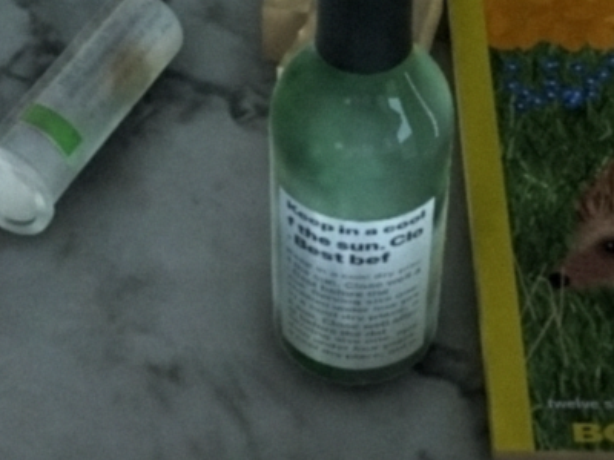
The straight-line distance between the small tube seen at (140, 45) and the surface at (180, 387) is 11.9 cm.
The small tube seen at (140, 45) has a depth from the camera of 61.2 cm.
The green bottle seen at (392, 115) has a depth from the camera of 48.0 cm.
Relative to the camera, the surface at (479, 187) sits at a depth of 59.6 cm.
